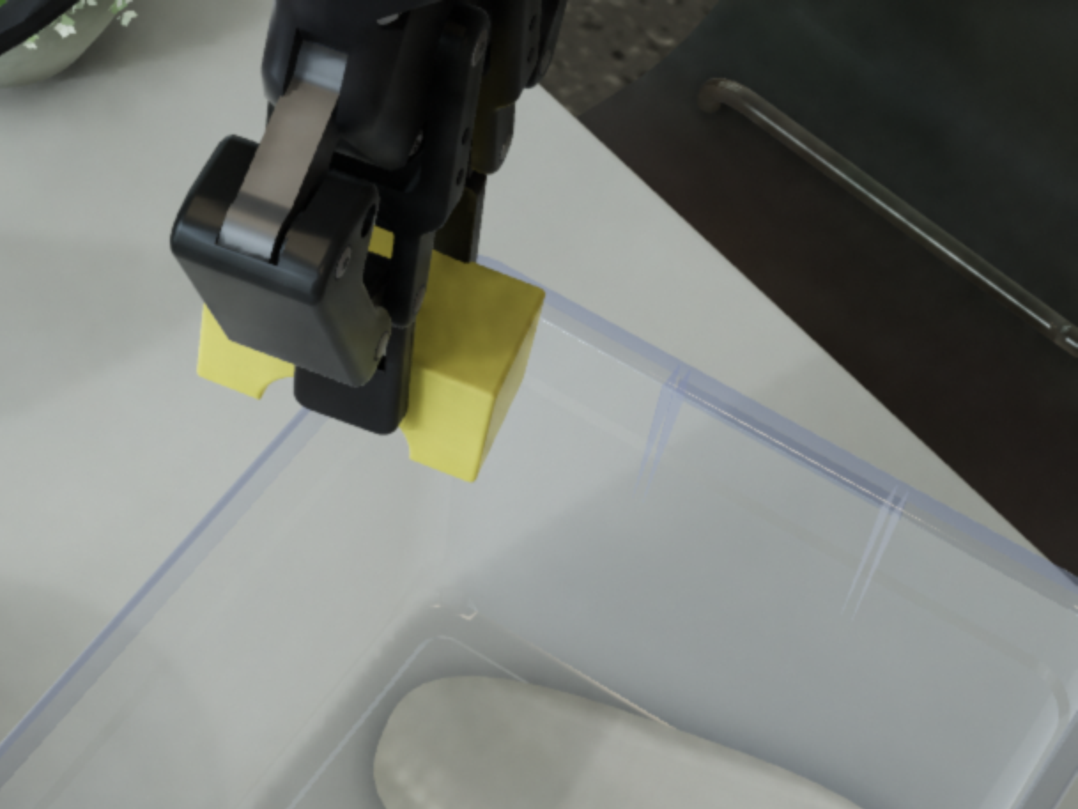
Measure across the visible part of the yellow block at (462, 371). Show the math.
Physical span: about 4.1 cm
Edge pixels: (437, 469), (490, 268)
Span in pixels = sqrt((490 - 437)^2 + (469 - 268)^2) = 208 px
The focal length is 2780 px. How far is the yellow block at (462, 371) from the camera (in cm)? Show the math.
Distance from the camera = focal length * physical span / span in pixels = 2780 * 4.1 / 208 = 54.8 cm
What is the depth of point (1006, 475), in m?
1.209
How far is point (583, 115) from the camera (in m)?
1.307
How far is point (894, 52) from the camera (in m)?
1.296
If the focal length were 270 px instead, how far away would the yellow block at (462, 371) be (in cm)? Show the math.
Distance from the camera = focal length * physical span / span in pixels = 270 * 4.1 / 208 = 5.3 cm
